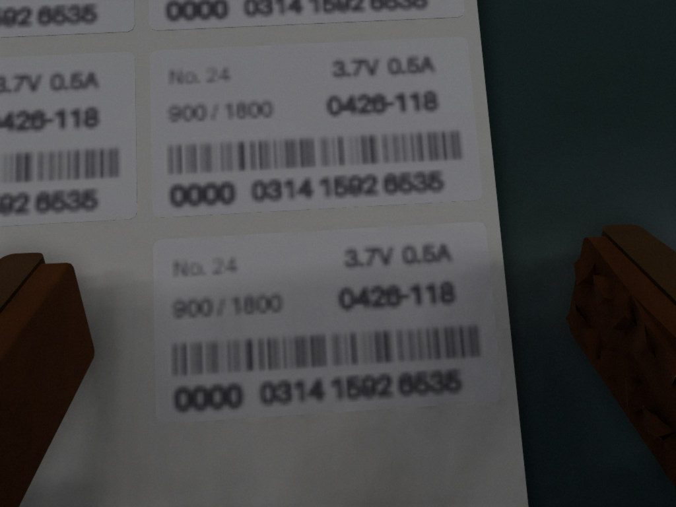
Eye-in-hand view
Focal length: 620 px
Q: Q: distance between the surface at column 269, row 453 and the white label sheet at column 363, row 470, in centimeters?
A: 1.2 cm.
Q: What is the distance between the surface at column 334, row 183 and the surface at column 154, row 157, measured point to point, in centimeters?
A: 2.5 cm.
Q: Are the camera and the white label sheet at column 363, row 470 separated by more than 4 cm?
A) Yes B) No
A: A
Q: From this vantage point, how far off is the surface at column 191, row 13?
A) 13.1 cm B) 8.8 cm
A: B
